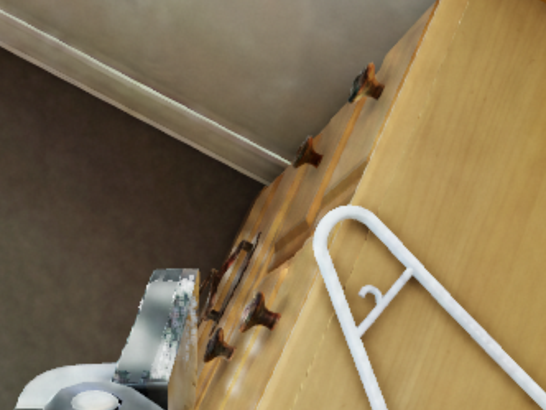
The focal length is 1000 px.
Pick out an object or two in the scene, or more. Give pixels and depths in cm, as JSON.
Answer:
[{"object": "white clothes hanger", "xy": [375, 392], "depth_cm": 53.8}]

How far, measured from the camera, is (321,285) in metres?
0.561

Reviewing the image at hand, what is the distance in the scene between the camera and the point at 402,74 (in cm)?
66.8

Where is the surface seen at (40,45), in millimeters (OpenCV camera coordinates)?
(-291, -199, 1248)

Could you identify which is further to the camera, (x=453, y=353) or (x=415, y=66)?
(x=415, y=66)

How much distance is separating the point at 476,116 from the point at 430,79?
3.5 centimetres

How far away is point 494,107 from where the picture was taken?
60.6 centimetres

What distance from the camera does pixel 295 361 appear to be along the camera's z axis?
1.790 feet

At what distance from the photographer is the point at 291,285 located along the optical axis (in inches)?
26.46

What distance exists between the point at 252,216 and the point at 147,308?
3.328 feet

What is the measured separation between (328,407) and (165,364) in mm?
424

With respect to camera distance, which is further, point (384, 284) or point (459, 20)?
point (459, 20)

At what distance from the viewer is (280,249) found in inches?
34.08

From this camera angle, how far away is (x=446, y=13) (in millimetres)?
621

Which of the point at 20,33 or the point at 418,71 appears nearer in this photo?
the point at 418,71

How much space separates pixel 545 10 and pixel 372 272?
0.210m

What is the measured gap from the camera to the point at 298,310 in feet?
2.002

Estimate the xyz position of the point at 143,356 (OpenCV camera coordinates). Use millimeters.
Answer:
(-16, 19, 128)
